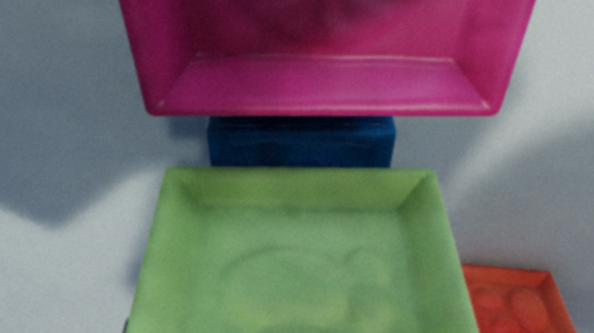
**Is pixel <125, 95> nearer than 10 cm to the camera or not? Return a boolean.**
False

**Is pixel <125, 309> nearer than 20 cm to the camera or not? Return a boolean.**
False

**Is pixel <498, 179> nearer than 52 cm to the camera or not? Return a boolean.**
True

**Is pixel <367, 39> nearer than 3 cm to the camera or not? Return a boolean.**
False

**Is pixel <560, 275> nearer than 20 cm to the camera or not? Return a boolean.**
False

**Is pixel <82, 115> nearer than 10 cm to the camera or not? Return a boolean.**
False

